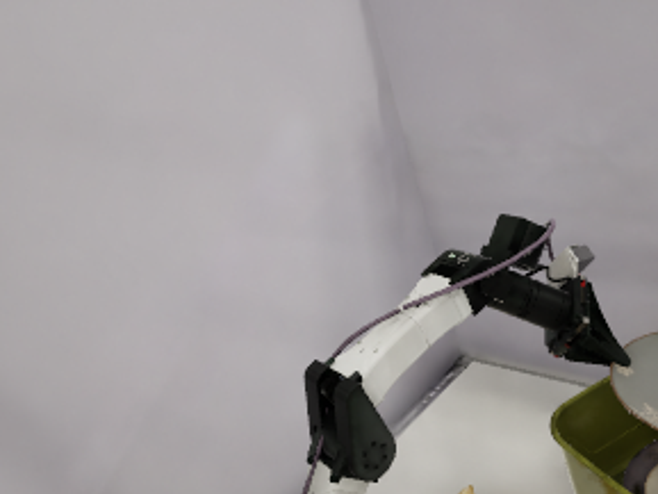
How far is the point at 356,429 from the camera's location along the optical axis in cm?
77.8

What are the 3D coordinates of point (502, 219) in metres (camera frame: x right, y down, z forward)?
(0.227, -0.034, 0.923)

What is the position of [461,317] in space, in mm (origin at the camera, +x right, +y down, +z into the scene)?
(162, 87, 857)

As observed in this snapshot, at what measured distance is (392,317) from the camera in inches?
33.30

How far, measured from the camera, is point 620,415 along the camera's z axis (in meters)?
1.06

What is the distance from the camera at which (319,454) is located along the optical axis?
2.716ft

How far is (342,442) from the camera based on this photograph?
0.79 metres

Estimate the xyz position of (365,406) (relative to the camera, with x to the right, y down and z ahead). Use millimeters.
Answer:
(41, 178, 780)

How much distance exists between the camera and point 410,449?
4.187 feet

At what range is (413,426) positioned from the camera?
1.33 meters

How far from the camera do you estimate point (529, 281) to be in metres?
0.92

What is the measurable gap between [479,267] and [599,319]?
0.693ft

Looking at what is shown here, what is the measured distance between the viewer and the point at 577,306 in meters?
0.91
